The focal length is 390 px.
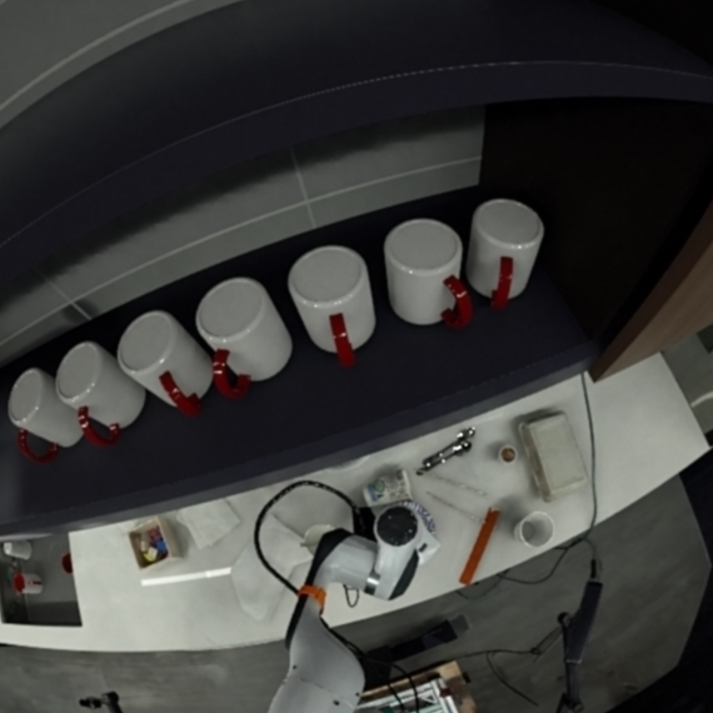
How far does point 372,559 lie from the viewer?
23.84 inches

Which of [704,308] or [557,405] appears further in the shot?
[557,405]

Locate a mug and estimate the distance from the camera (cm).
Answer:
(248,335), 37.4 cm

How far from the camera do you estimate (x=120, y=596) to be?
92.6cm

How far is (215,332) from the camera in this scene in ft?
1.235

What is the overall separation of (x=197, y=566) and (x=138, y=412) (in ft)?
2.504

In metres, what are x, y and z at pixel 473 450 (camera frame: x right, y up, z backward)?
(0.322, -0.259, -1.028)

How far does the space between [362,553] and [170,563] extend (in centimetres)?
72.5

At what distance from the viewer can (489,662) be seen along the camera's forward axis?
4.393 ft

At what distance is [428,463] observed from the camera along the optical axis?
102.7 cm

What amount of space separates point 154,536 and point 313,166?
110.6 centimetres

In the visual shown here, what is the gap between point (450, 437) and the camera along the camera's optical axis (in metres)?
1.054

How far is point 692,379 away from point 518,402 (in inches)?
24.43

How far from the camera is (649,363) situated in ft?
3.463

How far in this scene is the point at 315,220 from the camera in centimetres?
54.5

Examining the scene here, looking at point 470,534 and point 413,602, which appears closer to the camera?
point 413,602

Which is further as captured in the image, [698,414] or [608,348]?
[698,414]

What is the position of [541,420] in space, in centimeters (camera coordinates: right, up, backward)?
(49.4, -17.2, -96.4)
